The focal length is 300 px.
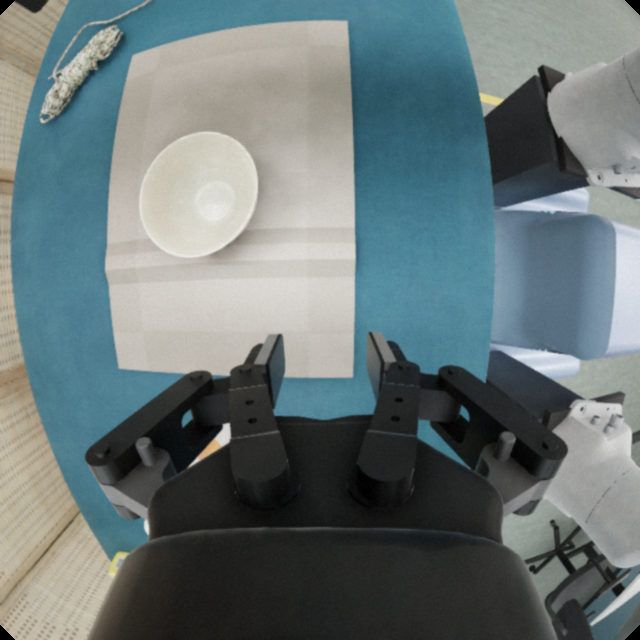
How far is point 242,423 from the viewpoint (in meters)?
0.074

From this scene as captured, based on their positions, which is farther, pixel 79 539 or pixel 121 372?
pixel 79 539

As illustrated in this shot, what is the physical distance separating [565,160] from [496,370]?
0.424 meters

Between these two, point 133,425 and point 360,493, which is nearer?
point 360,493

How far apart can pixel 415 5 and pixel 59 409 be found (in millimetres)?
808

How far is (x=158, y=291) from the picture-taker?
315 millimetres

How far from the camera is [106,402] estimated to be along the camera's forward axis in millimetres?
347

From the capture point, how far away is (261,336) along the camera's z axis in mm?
322

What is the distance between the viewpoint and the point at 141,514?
6.1 cm

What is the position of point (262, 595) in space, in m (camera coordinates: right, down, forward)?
(-0.005, 0.024, 0.018)

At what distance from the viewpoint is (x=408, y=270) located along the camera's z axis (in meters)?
0.309

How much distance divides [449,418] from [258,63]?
0.393m

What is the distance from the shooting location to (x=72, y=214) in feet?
0.981

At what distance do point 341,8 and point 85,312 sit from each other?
1.729 ft

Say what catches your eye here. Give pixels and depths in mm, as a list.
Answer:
- bowl (199,170): 276 mm

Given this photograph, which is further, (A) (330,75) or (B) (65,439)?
(B) (65,439)

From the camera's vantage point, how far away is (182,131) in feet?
0.919

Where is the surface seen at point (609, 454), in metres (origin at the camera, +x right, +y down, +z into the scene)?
(0.375, 0.174, 0.238)
